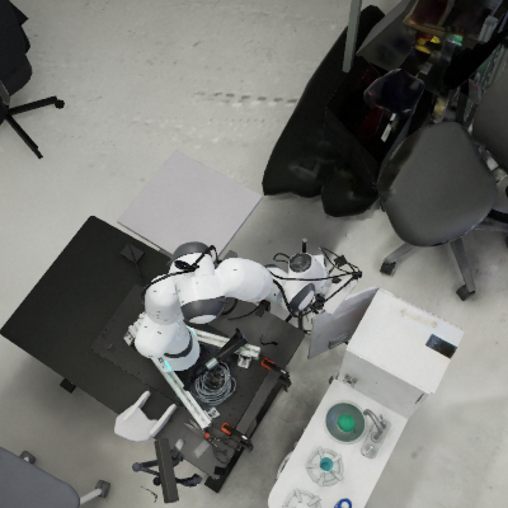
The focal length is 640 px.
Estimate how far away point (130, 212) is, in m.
2.67
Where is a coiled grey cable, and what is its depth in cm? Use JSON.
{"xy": [225, 395], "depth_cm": 220.4}
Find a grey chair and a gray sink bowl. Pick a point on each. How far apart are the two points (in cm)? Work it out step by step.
Grey chair: at (461, 186), depth ≈ 272.0 cm
Gray sink bowl: at (348, 409), depth ≈ 244.1 cm
Difference in the image plane ≈ 103.8 cm
Depth difference = 272.0 - 244.1 = 27.9 cm
Distance = √(difference in the image plane² + depth difference²) = √(103.8² + 27.9²) = 107.5 cm
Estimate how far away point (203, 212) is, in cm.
263.3
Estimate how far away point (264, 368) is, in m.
2.24
